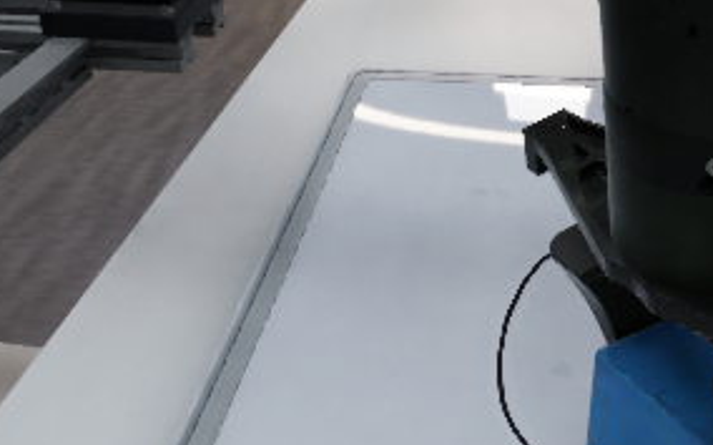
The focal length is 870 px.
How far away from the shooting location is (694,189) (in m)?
0.220

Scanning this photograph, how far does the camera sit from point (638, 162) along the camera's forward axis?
0.743 ft

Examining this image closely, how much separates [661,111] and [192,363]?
295 mm

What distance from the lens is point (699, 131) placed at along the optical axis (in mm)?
208

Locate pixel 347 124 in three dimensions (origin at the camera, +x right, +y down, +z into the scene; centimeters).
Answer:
(-0.5, -6.8, 59.8)

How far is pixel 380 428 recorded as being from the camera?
379 millimetres

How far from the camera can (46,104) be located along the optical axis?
615mm

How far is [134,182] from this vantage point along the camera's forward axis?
1.997 m

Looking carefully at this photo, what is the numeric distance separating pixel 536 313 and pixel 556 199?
0.325ft

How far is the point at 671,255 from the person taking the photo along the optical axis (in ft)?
0.779

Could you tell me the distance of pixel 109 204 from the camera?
1928 millimetres

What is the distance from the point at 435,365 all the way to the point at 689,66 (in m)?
0.233

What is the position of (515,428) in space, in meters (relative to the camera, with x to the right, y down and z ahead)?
(0.067, 0.084, 0.372)

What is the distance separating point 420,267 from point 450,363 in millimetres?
72

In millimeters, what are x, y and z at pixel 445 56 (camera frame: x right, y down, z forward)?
(75, -138, 712)

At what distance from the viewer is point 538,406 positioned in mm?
381
